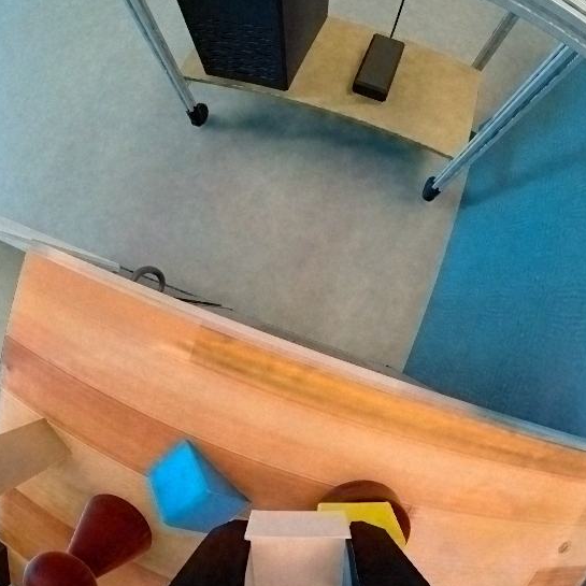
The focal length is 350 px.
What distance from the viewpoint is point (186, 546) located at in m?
0.134

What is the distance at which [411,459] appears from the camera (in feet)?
0.441

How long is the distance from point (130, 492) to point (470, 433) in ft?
0.529

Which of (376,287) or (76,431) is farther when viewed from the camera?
(376,287)

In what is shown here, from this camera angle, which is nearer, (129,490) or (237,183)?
(129,490)

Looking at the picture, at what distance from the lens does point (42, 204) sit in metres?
0.718

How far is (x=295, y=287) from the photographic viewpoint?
682 millimetres

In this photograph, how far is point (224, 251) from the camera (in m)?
0.692

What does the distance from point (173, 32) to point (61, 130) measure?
0.399m

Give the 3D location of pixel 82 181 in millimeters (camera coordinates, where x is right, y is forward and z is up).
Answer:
(-510, 717, 273)

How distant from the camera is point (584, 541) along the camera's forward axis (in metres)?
0.124

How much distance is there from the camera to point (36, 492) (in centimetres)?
13.8

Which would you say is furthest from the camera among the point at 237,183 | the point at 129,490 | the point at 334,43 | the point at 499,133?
the point at 237,183

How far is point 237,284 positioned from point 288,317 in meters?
0.121

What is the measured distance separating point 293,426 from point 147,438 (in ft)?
0.216

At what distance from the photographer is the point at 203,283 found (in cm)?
68.9

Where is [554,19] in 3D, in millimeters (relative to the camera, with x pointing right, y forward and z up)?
(123, 99, 134)
